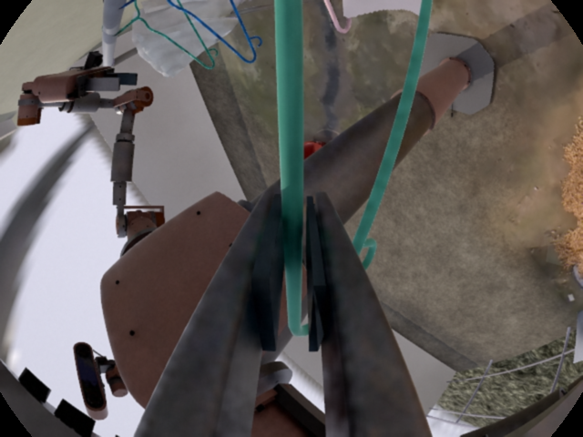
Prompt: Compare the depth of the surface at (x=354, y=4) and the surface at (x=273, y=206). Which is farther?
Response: surface at (x=354, y=4)

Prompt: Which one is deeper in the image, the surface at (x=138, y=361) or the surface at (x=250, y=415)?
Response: surface at (x=138, y=361)

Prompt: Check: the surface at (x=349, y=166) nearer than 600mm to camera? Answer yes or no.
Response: Yes

